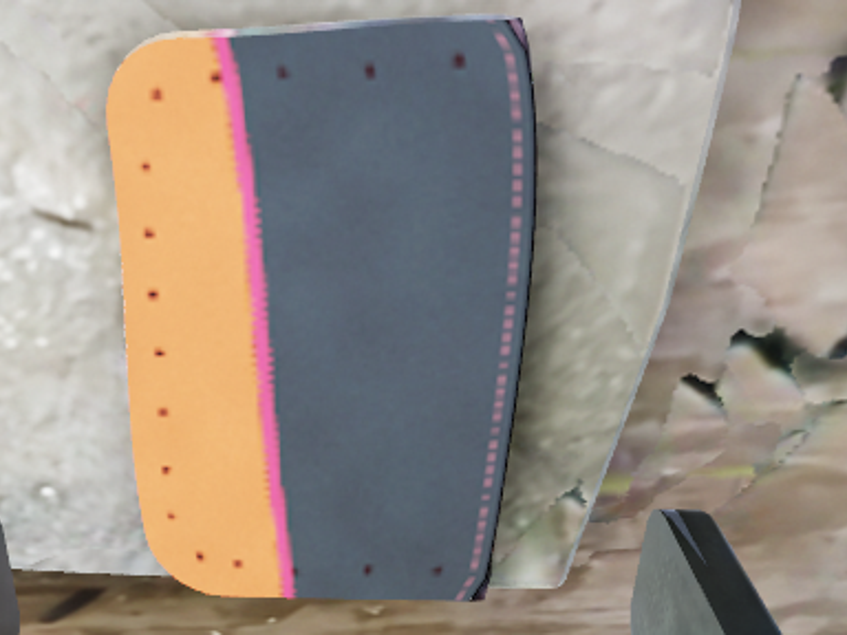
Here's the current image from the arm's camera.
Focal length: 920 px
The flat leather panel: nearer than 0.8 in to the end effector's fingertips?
No
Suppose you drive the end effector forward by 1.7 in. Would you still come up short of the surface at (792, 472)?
Yes
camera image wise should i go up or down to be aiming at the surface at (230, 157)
The answer is up.
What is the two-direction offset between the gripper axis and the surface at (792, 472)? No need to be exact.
It's 4 in right and 2 in down.
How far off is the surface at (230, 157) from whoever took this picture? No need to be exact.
6 in.
